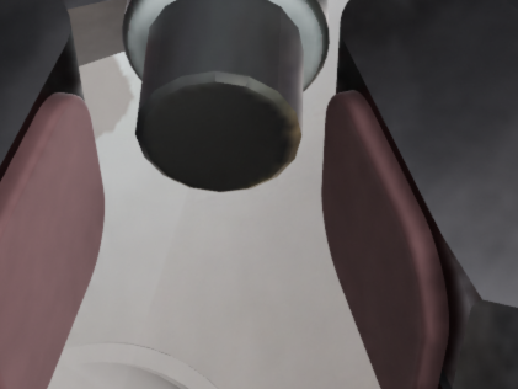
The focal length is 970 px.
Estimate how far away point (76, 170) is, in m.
0.112
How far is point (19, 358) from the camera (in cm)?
10.2
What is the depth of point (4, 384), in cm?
9.9
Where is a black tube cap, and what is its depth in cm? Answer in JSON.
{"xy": [204, 136], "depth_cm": 12.5}
